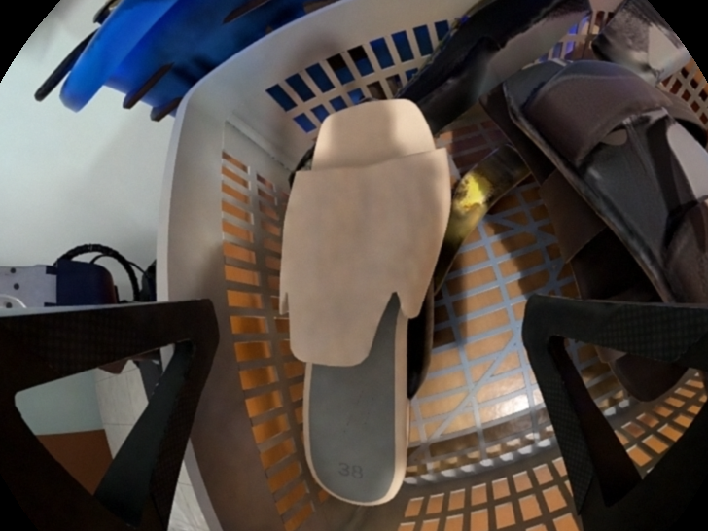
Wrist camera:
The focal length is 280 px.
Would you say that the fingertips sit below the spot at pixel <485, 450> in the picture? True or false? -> False.
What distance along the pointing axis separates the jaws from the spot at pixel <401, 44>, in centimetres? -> Projected onto the approach axis, the distance from the fingertips to the spot at pixel <401, 44> comes to 16.7 cm.
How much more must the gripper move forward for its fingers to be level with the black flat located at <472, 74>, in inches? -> Measured along the approach axis, the fingertips are short of the black flat located at <472, 74> by 4.1 in.
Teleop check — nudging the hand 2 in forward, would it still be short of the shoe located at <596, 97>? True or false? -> False.
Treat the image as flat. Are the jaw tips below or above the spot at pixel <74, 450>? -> In the image, the jaw tips are above the spot at pixel <74, 450>.
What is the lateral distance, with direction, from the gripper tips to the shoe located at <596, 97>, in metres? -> The lateral offset of the shoe located at <596, 97> from the gripper fingertips is 0.097 m to the right.
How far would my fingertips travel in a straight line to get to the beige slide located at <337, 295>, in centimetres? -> The distance from the fingertips to the beige slide located at <337, 295> is 3.9 cm.
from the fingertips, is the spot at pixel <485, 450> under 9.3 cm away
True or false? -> False.
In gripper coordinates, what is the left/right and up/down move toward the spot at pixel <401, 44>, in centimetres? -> In the gripper's frame, pointing the fingers straight at the spot at pixel <401, 44> calls for a shift of 3.4 cm to the right and 15.6 cm up.
